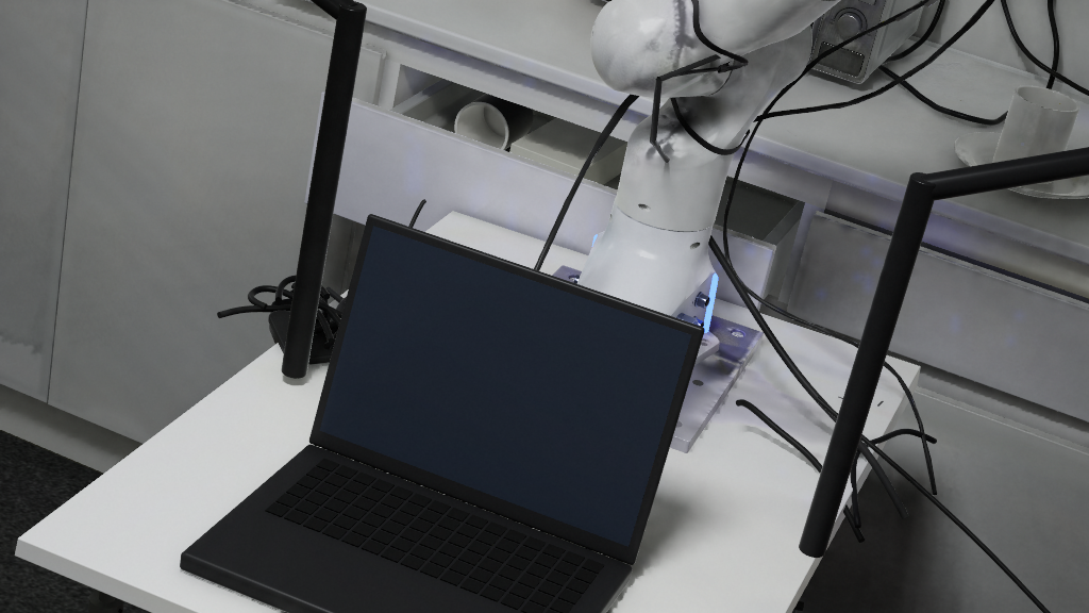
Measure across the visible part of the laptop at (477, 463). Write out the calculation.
Physical span: about 32.8 cm
Edges: (317, 408), (647, 521)
Span in pixels = sqrt((647 - 317)^2 + (521 - 408)^2) = 349 px
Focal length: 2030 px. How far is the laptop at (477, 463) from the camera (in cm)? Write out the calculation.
Distance from the camera = focal length * physical span / span in pixels = 2030 * 32.8 / 349 = 190.8 cm
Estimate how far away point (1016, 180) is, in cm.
174.4
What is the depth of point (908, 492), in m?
2.582
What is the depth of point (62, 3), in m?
2.821
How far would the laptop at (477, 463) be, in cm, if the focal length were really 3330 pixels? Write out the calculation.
Distance from the camera = focal length * physical span / span in pixels = 3330 * 32.8 / 349 = 313.0 cm
